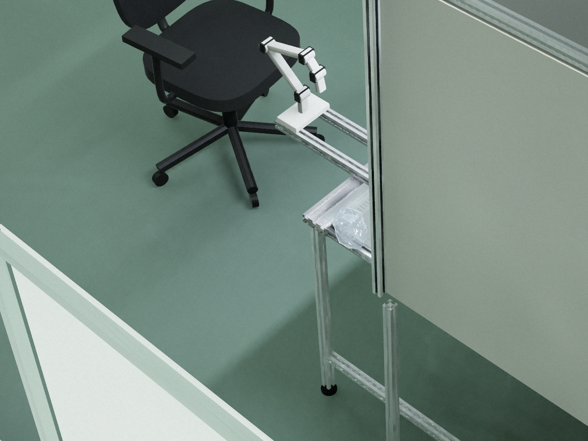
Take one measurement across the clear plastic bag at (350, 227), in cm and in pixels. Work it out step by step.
True size: about 8.5 cm
Edge pixels: (335, 232), (365, 223)
Apparent size = sqrt((365 - 335)^2 + (232 - 223)^2) = 31 px
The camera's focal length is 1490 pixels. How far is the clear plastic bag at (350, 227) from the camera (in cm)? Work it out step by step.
Depth = focal length * true size / apparent size = 1490 * 8.5 / 31 = 408.5 cm
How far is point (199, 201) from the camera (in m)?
5.314
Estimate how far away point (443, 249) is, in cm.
371.8
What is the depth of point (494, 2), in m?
3.109
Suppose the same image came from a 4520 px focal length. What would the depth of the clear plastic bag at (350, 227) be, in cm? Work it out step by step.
Depth = focal length * true size / apparent size = 4520 * 8.5 / 31 = 1239.4 cm
